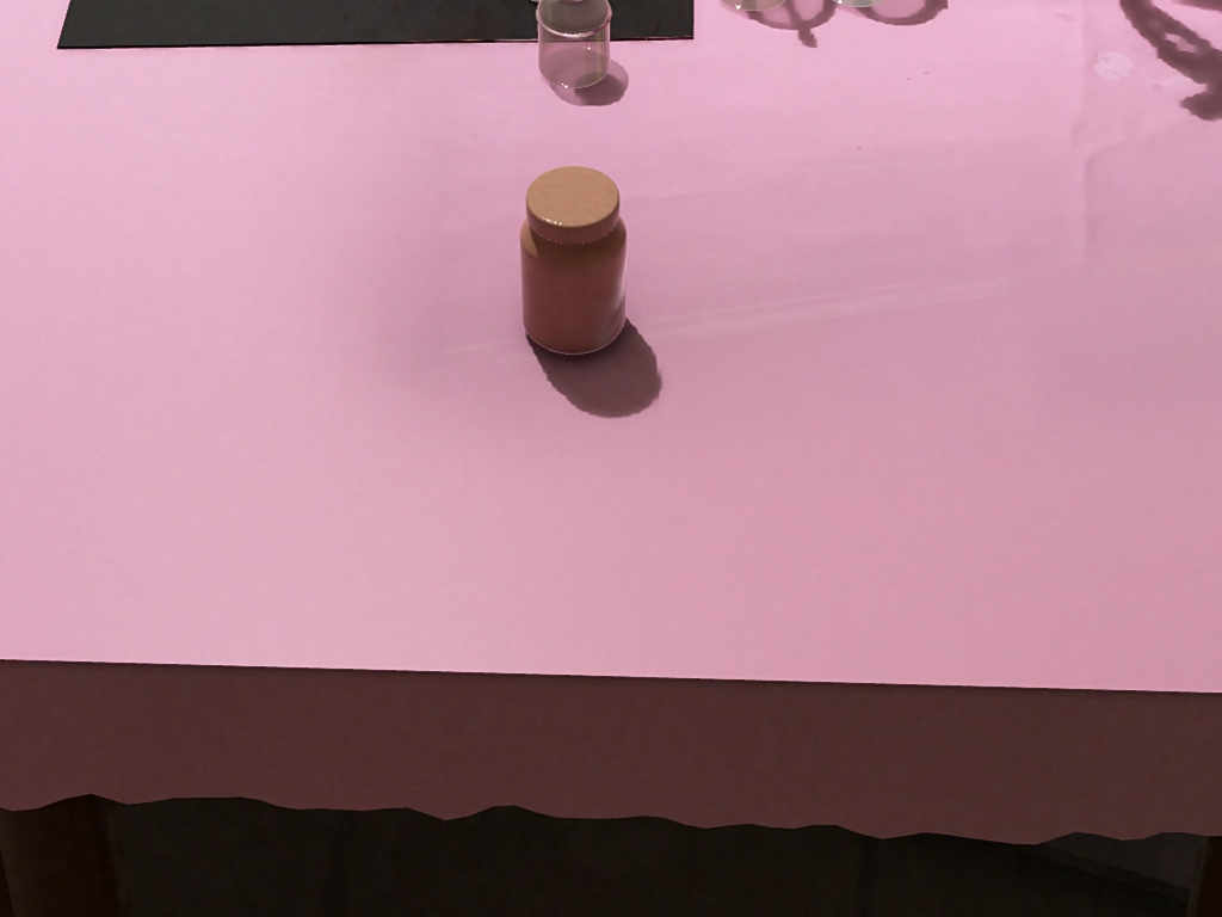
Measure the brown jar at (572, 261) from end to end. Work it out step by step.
Physical size ≈ 10.9 cm
Edge pixels: (572, 166), (572, 354)
Size in pixels = 354 − 166 = 188 px
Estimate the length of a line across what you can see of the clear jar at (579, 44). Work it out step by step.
Physical size ≈ 4.4 cm
Edge pixels: (538, 44), (609, 44)
Size in pixels = 609 − 538 = 71 px
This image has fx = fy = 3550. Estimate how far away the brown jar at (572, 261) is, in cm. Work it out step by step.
Depth = focal length × physical size ÷ size in pixels = 3550 × 10.9 ÷ 188 = 205.8 cm
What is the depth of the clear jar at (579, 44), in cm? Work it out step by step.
Depth = focal length × physical size ÷ size in pixels = 3550 × 4.4 ÷ 71 = 220.0 cm
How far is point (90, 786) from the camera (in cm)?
196.5
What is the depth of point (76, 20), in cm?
224.2
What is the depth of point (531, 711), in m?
1.885
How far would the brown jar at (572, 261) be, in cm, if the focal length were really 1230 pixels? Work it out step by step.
Depth = focal length × physical size ÷ size in pixels = 1230 × 10.9 ÷ 188 = 71.3 cm
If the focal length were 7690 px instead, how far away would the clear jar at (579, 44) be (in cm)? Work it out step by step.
Depth = focal length × physical size ÷ size in pixels = 7690 × 4.4 ÷ 71 = 476.6 cm
